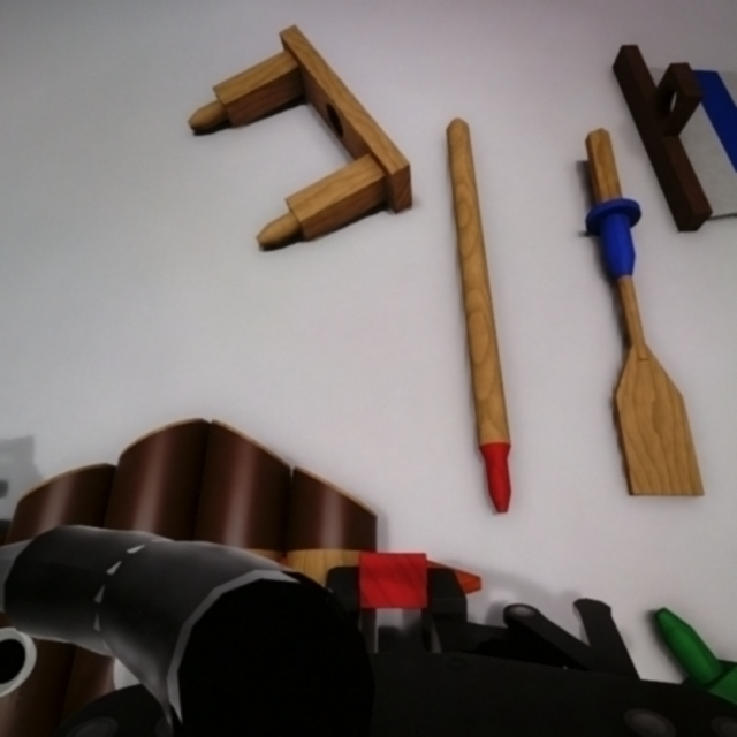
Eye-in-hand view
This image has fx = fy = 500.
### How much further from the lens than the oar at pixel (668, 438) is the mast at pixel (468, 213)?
approx. 4.1 centimetres

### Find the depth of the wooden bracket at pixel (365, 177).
approx. 22.8 centimetres

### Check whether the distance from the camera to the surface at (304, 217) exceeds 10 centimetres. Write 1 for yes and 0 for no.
1

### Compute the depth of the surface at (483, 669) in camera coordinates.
approx. 7.6 centimetres

